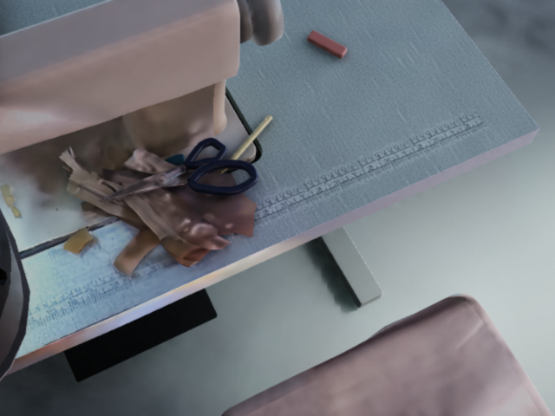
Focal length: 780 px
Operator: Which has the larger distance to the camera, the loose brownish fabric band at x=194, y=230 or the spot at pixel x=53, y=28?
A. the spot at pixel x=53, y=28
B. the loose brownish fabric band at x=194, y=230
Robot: B
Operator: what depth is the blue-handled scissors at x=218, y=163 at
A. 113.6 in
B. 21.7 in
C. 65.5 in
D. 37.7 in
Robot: D
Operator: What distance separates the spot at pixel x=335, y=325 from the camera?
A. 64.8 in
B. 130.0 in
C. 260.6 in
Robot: A
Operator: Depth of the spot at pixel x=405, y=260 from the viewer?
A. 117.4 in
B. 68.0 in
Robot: B
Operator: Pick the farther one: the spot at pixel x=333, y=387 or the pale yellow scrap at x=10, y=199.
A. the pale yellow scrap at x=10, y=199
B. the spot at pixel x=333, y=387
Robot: B
